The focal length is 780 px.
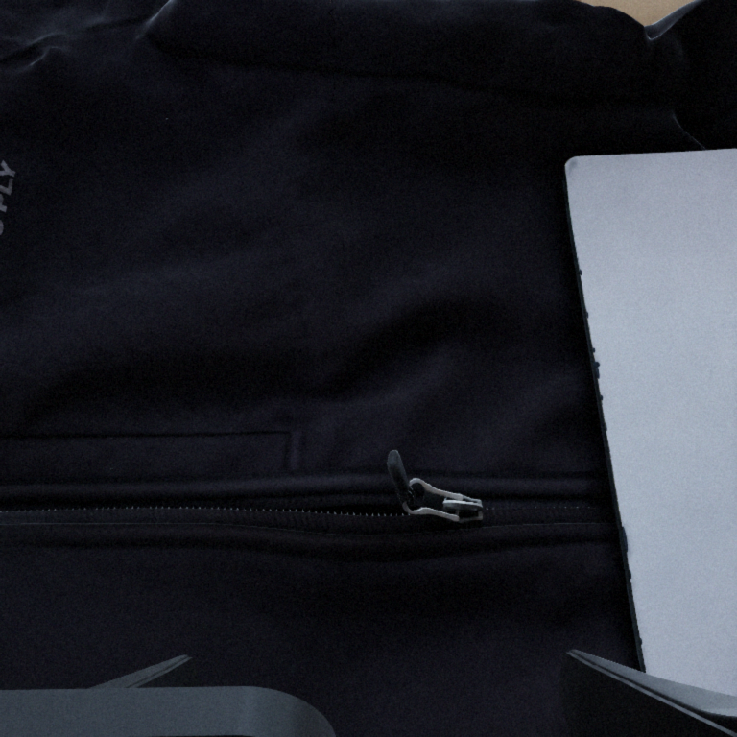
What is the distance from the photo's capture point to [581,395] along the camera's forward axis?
27.1cm

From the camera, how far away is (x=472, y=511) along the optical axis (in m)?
0.245

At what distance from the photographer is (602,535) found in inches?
9.97

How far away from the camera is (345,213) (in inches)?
11.25

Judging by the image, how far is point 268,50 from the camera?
291mm

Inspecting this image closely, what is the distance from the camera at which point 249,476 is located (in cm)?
25.2

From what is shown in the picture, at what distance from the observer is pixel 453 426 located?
10.47 inches

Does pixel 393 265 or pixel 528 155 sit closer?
pixel 393 265

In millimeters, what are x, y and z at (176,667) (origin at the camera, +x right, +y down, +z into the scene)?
(-35, 55, 142)

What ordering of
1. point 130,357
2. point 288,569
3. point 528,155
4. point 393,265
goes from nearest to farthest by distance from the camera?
point 288,569, point 130,357, point 393,265, point 528,155

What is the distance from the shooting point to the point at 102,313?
0.265m

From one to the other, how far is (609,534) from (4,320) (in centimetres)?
22.0

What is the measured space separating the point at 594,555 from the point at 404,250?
12.6cm

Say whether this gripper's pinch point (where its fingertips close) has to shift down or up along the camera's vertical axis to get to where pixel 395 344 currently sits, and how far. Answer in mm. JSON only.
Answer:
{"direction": "up", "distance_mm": 70}

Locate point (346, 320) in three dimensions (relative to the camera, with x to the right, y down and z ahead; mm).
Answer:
(-7, -16, 265)

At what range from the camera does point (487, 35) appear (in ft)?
0.923

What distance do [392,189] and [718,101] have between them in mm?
138

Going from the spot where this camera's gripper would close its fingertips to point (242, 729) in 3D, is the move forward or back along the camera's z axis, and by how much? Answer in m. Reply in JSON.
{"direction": "back", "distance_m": 0.118}

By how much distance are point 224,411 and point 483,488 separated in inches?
3.59

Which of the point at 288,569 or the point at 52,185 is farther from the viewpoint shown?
the point at 52,185

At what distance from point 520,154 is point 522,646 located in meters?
0.182

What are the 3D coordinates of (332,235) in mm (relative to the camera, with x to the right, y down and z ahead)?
(-13, -47, 274)

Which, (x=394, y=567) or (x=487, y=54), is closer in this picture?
(x=394, y=567)

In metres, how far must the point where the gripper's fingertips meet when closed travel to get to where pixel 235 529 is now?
0.093

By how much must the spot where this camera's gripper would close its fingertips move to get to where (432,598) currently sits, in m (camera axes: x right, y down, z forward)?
(0.018, 0.011, 0.087)

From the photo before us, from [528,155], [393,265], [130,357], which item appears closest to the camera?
[130,357]

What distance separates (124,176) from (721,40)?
9.38 inches
